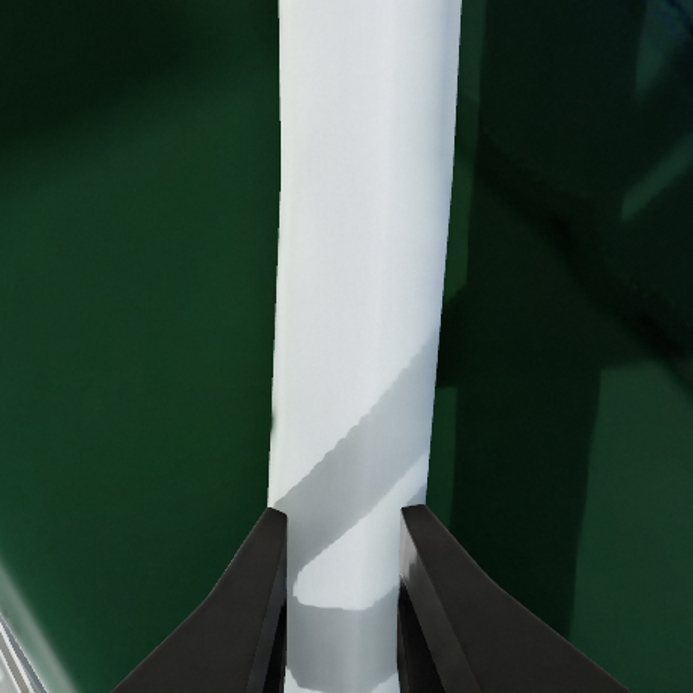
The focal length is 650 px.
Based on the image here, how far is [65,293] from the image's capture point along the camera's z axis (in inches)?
5.33

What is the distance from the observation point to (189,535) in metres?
0.143

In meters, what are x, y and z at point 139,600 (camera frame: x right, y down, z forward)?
(-0.046, 0.057, 0.145)

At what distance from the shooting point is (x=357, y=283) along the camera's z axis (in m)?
0.094

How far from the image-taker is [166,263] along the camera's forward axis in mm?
135

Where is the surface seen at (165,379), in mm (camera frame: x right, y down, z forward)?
(-39, 7, 138)

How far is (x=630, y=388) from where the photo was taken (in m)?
0.141

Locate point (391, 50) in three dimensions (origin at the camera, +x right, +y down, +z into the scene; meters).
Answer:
(0.006, -0.040, 0.089)

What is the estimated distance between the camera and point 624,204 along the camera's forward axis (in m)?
0.135

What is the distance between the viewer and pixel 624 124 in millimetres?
133

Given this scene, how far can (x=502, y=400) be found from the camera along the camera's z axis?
141mm

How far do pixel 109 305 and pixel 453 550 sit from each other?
0.291 ft

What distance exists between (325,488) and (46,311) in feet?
0.249

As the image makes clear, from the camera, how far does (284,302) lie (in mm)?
101
